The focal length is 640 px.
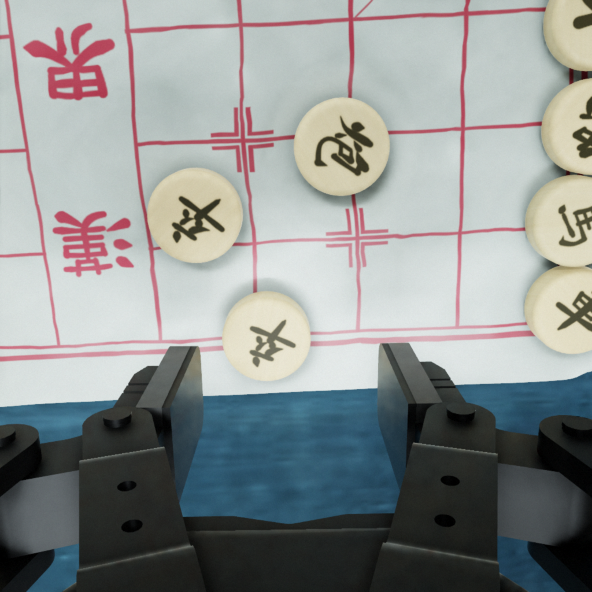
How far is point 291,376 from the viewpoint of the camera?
0.641 ft

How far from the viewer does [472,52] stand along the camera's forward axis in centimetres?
17.1

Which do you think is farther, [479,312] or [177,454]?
[479,312]

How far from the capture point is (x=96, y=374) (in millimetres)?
194

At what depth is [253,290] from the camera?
188 mm

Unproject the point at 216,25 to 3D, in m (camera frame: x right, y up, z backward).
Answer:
(-0.021, 0.071, -0.168)

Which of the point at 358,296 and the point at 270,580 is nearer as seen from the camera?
the point at 270,580

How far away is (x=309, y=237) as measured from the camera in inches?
7.22

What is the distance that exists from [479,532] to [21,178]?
0.506 feet

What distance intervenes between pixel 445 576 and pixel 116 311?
14.4 cm

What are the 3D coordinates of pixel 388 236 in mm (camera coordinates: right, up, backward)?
(26, 17, -184)

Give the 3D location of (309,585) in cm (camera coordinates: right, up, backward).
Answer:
(0.2, -3.4, -7.5)

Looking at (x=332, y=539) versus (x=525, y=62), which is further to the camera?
(x=525, y=62)

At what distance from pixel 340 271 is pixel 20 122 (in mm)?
97

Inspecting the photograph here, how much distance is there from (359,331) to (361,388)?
0.018 meters

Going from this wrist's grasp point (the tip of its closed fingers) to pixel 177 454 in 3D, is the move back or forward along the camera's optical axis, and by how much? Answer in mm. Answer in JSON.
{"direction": "back", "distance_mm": 27}

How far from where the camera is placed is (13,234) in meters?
0.182

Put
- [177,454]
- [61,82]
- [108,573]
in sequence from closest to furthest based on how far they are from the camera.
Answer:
[108,573] < [177,454] < [61,82]

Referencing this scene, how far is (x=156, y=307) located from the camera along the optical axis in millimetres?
189

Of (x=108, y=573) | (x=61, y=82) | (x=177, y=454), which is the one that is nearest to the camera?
(x=108, y=573)

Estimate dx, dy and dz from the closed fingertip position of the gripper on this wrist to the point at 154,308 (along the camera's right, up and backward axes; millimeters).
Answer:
(-40, 19, -34)

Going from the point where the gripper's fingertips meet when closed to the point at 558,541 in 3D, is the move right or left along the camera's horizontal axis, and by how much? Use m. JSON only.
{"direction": "right", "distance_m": 0.046}

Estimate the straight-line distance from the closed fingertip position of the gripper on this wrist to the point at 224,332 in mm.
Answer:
35

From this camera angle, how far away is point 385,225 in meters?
0.183

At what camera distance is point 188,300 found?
18.8 centimetres

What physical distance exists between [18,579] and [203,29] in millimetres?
135
